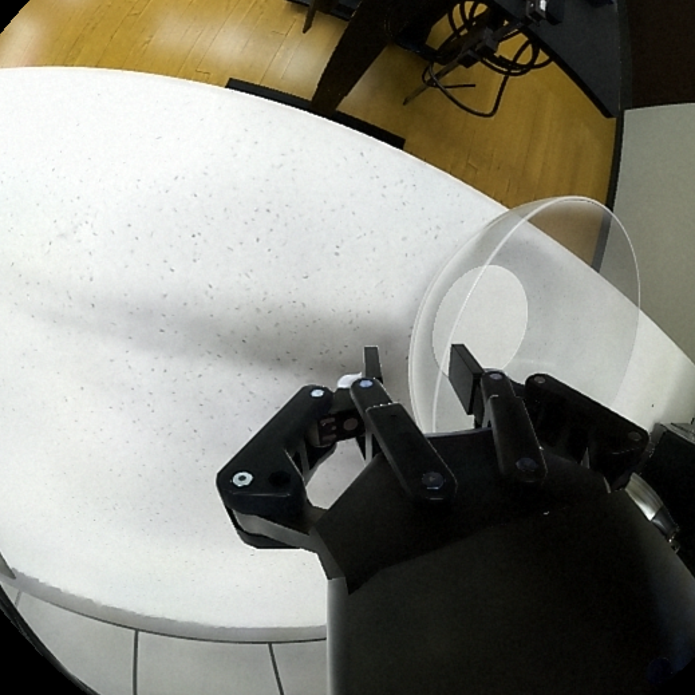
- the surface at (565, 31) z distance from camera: 18 cm
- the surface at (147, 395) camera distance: 19 cm
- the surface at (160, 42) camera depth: 60 cm
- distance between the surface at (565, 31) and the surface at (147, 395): 56 cm
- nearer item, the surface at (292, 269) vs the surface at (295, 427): the surface at (295, 427)
